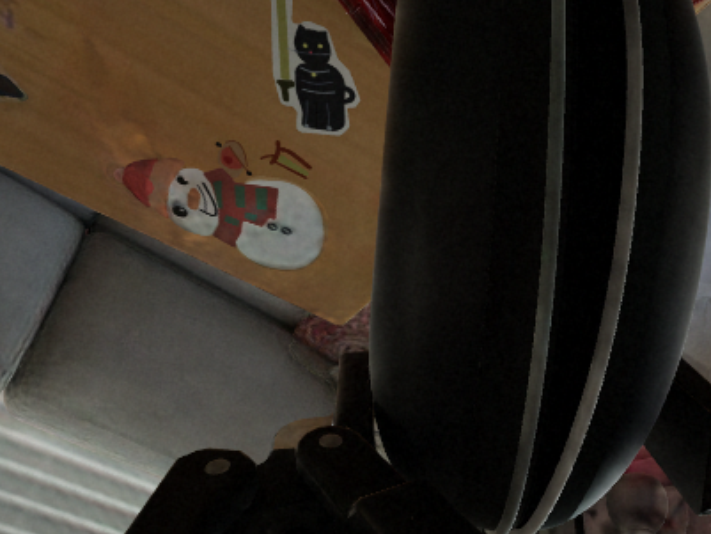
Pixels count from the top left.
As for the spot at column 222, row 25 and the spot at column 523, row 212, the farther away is the spot at column 222, row 25.
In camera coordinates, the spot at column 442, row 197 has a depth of 11.6 centimetres.
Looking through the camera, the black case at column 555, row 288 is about 11.1 centimetres away.
